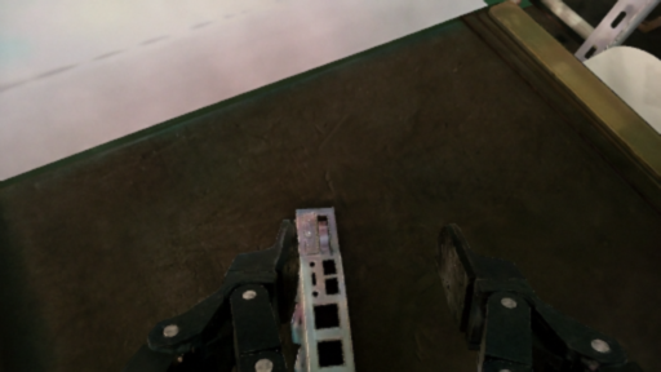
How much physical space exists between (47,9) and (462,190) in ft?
1.790

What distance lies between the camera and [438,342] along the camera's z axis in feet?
0.898

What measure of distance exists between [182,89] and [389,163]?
0.937 ft

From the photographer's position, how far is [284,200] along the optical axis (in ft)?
1.011

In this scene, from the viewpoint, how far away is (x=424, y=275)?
0.964 ft

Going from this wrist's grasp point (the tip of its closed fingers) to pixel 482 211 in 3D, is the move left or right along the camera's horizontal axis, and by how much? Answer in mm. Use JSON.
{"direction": "right", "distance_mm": 99}

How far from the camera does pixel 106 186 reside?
0.297 meters

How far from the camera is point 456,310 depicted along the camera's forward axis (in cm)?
13.5

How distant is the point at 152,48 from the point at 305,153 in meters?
0.309

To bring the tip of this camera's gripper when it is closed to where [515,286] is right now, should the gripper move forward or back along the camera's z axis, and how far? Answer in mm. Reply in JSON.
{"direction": "back", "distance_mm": 48}

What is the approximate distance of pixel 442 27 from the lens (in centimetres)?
41.4

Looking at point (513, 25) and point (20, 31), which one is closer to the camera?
point (513, 25)

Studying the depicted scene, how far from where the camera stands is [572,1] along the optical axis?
1.091 m

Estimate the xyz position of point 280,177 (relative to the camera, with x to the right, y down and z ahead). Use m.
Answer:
(-0.037, -0.006, 0.317)

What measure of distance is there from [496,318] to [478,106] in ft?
0.976

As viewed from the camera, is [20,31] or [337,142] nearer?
[337,142]

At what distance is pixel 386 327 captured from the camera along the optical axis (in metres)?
0.274

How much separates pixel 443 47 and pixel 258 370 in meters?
0.374

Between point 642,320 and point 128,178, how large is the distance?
370 mm

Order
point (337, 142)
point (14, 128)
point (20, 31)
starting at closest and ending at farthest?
point (337, 142) < point (14, 128) < point (20, 31)

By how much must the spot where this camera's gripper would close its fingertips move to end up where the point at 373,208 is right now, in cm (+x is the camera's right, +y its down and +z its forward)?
(1.7, -0.3, 14.7)

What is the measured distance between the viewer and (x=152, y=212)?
0.293m

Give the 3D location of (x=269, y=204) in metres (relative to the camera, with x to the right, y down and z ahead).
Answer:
(-0.044, 0.013, 0.305)

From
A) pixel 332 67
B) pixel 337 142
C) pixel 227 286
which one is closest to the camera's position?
pixel 227 286

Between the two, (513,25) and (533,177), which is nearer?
(533,177)

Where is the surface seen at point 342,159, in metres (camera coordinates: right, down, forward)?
(0.009, -0.020, 0.330)

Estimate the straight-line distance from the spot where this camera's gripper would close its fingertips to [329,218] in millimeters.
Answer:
120
